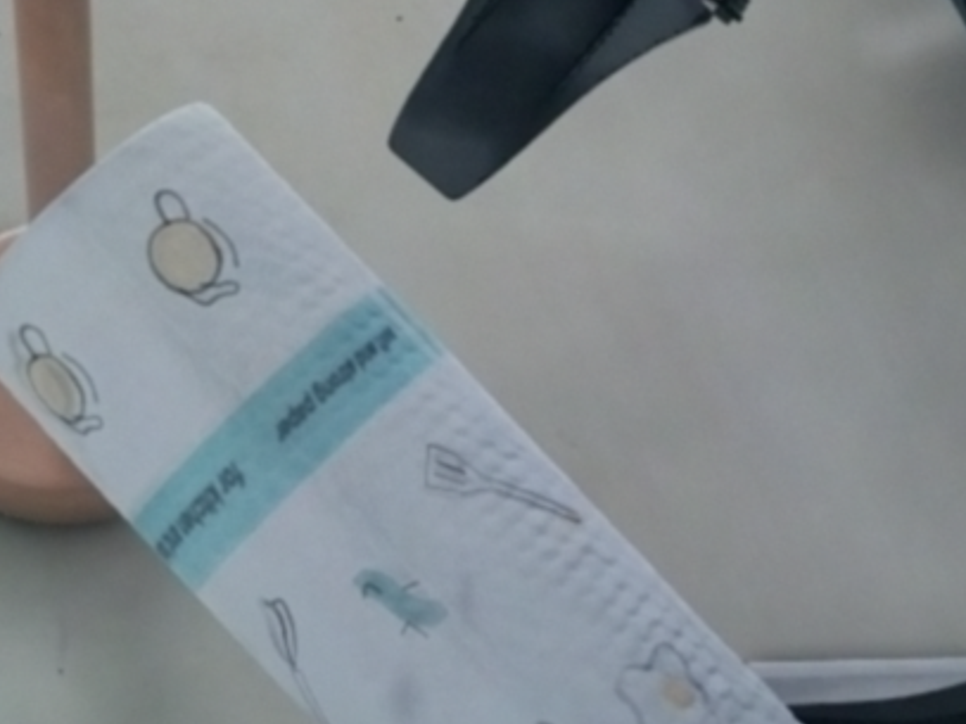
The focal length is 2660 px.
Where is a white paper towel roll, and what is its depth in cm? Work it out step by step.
Location: (231, 380)
Edges: (298, 704), (551, 463)
Span in pixels = sqrt((551 - 298)**2 + (704 - 463)**2) = 349 px
Actual span ~ 7.8 cm
Distance = focal length * actual span / span in pixels = 2660 * 7.8 / 349 = 59.4 cm
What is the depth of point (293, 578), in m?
0.58
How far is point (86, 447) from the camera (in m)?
0.60
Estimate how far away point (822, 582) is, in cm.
103.1
